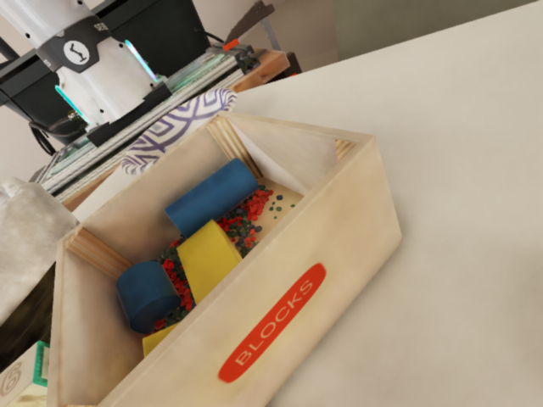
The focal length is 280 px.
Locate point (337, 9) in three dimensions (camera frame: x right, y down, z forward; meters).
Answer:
(0.155, -0.458, 0.657)

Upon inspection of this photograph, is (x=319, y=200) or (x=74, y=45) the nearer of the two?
(x=319, y=200)

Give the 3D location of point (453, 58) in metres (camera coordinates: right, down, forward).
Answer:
(0.145, -0.115, 0.221)

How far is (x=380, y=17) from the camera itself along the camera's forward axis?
611mm

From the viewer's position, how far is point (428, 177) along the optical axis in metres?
0.153

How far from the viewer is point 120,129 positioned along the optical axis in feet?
1.688

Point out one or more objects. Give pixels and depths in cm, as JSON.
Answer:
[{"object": "short blue cylinder", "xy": [142, 281], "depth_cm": 15.4}]

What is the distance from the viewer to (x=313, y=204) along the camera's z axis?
3.53 inches

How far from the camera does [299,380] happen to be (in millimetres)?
113

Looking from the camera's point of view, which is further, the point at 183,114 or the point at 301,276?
the point at 183,114

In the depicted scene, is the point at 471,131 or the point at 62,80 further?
the point at 62,80

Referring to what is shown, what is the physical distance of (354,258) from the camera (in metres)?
0.114

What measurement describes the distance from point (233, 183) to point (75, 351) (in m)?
0.116

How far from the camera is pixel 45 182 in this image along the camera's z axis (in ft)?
1.694

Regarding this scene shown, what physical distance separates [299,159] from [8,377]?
0.196 metres

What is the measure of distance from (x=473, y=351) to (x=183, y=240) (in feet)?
0.570

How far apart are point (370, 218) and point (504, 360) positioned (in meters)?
0.061

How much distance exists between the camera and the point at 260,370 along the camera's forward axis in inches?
4.02
